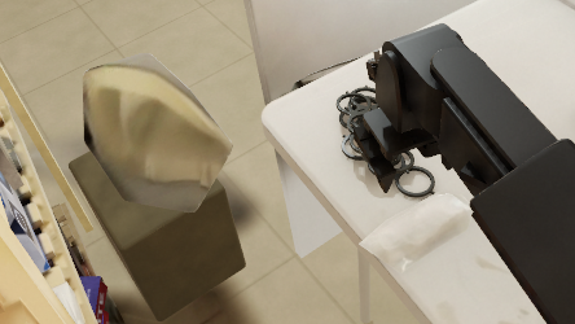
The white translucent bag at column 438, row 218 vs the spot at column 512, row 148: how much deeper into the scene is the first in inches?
14.8 inches
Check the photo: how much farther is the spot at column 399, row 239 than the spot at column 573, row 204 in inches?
16.6 inches
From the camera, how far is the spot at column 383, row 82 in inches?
24.4 inches
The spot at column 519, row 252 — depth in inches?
16.3 inches
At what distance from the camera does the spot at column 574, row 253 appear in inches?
15.5 inches
